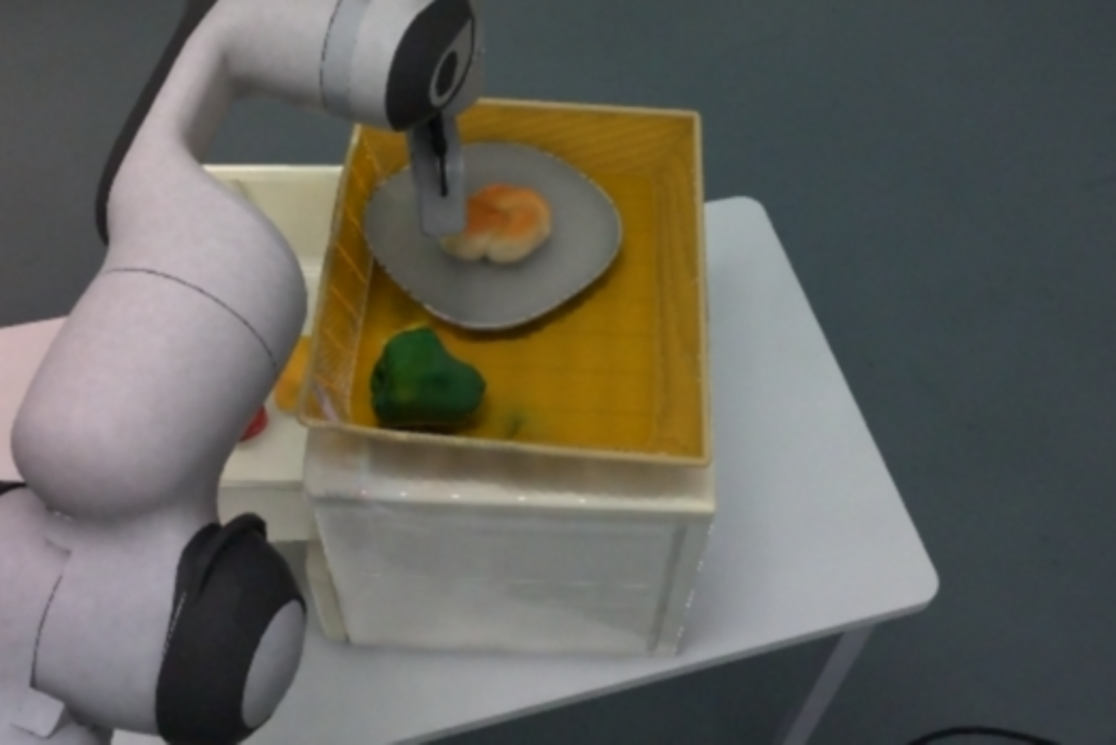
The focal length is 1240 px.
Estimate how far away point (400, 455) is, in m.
1.045
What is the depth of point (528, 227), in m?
1.129
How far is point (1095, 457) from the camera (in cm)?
236.8
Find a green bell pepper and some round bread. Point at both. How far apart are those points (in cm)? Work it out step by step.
Green bell pepper: pixel (451, 387), depth ≈ 101.0 cm
Round bread: pixel (493, 216), depth ≈ 114.0 cm
Gap across the image ≈ 15.1 cm
Depth gap = 114.0 − 101.0 = 13.0 cm
Straight-line distance = √(gap across the image² + depth gap²) = √(15.1² + 13.0²) = 19.9 cm
